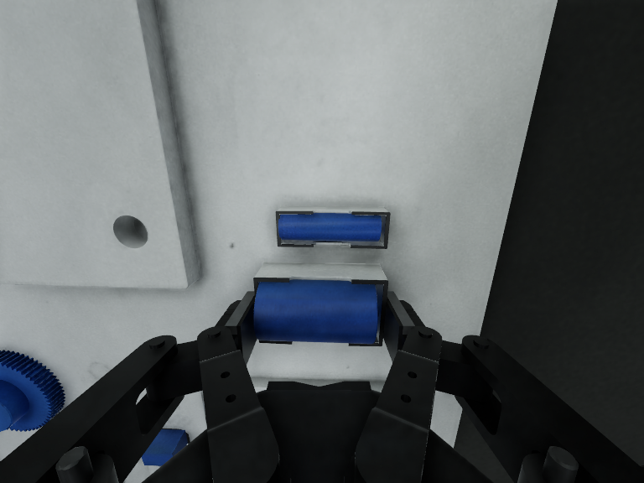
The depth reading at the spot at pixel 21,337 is 168 mm.
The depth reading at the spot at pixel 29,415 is 176 mm.
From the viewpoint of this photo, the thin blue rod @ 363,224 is 121 mm away.
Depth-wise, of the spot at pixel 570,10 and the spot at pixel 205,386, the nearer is the spot at pixel 205,386.
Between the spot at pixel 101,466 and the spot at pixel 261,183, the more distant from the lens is the spot at pixel 261,183.
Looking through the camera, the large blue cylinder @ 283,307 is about 118 mm away.
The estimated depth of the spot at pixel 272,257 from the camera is 144 mm.
